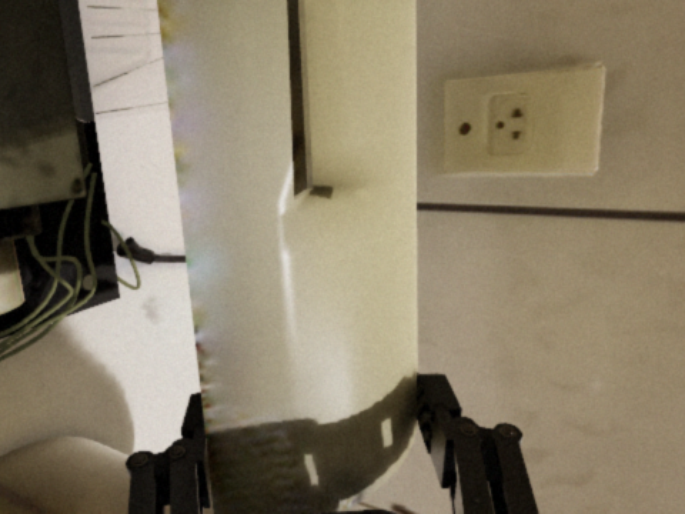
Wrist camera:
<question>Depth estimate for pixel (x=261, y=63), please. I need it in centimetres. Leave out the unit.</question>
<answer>9.7</answer>
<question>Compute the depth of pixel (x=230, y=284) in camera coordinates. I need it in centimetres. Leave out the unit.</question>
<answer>10.9</answer>
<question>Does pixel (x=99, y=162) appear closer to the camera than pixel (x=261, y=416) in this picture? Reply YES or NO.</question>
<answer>NO.</answer>
